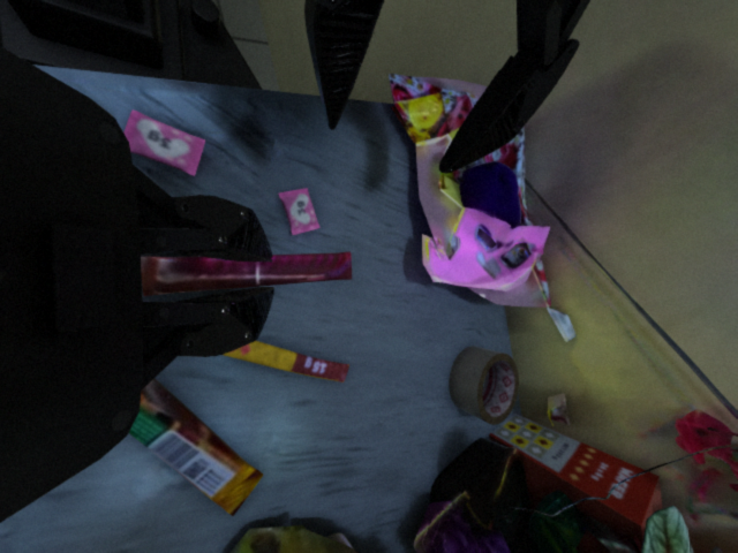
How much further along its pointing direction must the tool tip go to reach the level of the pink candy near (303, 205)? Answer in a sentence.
In the pointing direction, the distance still to close between the jaws and the pink candy near (303, 205) is 5.7cm.
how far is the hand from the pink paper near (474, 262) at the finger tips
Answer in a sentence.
The pink paper near (474, 262) is located 24.2cm from the end effector's fingertips.
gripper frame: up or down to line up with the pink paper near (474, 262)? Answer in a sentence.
For pointing at the pink paper near (474, 262), the required vertical shift in gripper coordinates is up.
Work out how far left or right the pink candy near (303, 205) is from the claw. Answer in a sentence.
The left/right displacement of the pink candy near (303, 205) relative to the tool tip is 0.9cm to the right.
